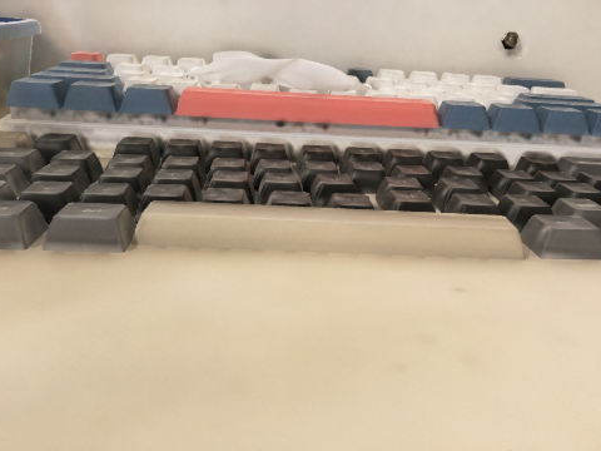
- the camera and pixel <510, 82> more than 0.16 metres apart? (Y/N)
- Y
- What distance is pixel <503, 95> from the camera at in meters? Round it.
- roughly 0.31 metres
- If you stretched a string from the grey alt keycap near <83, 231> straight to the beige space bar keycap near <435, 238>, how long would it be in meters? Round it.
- roughly 0.10 metres
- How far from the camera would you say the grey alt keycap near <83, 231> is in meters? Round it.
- roughly 0.17 metres
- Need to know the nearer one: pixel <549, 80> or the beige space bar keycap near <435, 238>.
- the beige space bar keycap near <435, 238>
